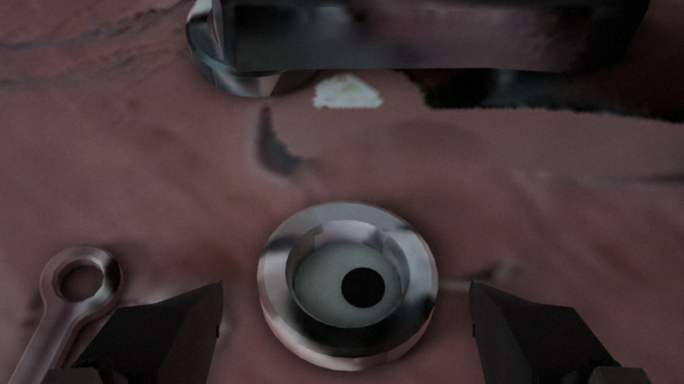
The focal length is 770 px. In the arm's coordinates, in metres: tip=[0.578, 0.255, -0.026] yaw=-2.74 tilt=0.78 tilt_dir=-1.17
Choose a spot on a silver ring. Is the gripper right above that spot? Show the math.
Silver ring: at (359, 277)
Where the gripper would land: (344, 306)
Gap right in the picture ~ 0.004 m
Gap up in the picture ~ 0.006 m
Picture right, in the arm's axes = (cos(yaw), sin(yaw)) = (cos(-2.74), sin(-2.74)) = (-0.920, -0.391)
Picture up, in the arm's axes = (-sin(yaw), cos(yaw)) = (0.391, -0.920)
Move = gap right * picture right + gap up * picture up = 0.004 * (-0.920, -0.391) + 0.006 * (0.391, -0.920) = (-0.001, -0.007) m
Target = tip + move = (0.578, 0.255) + (-0.001, -0.007) = (0.577, 0.248) m
Length of the move = sqrt((-0.001)**2 + (-0.007)**2) = 0.007 m
Lined up (within 0.02 m)? 0.007 < 0.02, so yes
